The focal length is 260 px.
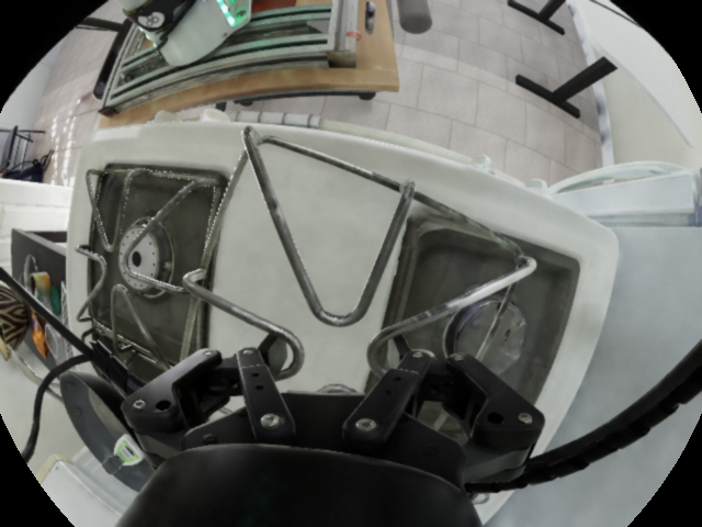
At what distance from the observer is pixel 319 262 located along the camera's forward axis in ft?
0.751

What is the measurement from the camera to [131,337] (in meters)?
0.244

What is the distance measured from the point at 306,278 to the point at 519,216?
0.205 metres

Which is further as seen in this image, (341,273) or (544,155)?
(544,155)

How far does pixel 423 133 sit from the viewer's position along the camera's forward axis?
3.531ft

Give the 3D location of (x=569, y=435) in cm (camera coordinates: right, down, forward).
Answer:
(31.9, 25.0, 22.9)

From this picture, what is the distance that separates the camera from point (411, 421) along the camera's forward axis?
0.070 metres

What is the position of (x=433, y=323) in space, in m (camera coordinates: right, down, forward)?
(0.084, 0.060, 0.252)

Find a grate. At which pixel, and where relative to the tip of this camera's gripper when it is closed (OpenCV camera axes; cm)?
[486, 290], offset (8.7, -3.4, -2.7)

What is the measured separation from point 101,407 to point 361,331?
37.9 centimetres

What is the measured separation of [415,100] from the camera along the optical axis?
3.479ft

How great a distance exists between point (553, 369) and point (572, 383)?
45mm

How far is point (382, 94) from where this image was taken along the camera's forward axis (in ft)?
3.483

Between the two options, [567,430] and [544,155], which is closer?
[567,430]

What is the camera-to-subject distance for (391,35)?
11.92 inches

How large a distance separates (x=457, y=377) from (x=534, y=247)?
202 mm

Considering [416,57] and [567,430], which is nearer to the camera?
[567,430]

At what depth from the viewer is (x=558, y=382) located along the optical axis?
23.4 centimetres
